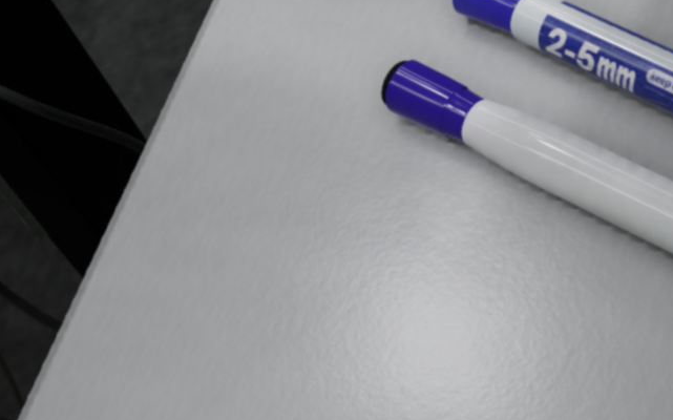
measured depth of the white marker near (544, 148) (centimetres):
47.2
the spot at pixel (472, 95) depth value (centimetres):
49.4
d(the spot at pixel (413, 100), the white marker near (544, 148)) (centimetres):
4.9
range to the spot at pixel (617, 163) (centimetres):
46.2
range the spot at pixel (617, 163) to the spot at pixel (478, 119) (centimetres):
4.7
the spot at pixel (548, 11) observed depth (centimetres):
49.9
